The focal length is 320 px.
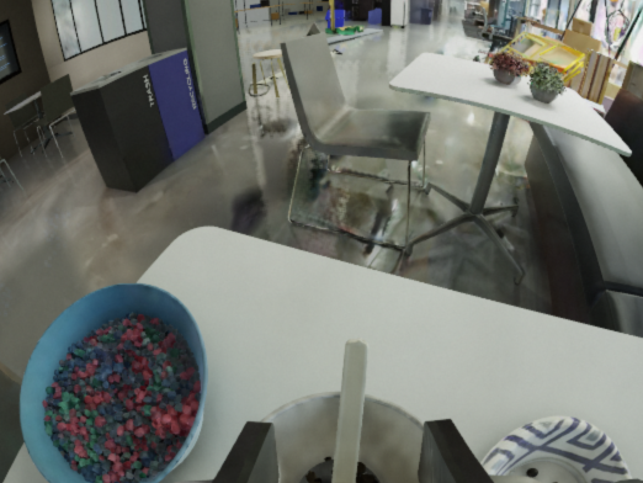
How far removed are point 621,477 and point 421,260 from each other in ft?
4.097

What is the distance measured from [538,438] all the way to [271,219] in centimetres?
151.0

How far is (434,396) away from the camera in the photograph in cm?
22.3

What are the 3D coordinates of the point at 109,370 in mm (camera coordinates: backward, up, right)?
(-205, -101, -172)

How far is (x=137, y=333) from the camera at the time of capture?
225 mm

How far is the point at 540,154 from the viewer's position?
1440 millimetres

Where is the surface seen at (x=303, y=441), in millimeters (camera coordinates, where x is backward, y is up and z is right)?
(-149, -106, -11)

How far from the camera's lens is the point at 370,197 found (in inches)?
66.55

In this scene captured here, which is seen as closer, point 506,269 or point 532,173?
point 506,269

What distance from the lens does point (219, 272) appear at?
331mm

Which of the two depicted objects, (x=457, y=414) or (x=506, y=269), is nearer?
(x=457, y=414)

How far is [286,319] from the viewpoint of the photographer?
285mm

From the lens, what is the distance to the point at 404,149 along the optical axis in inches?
43.59

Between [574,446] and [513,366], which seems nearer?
[574,446]

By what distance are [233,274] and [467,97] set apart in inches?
30.51

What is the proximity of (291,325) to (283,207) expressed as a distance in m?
1.416

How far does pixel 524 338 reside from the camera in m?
0.251

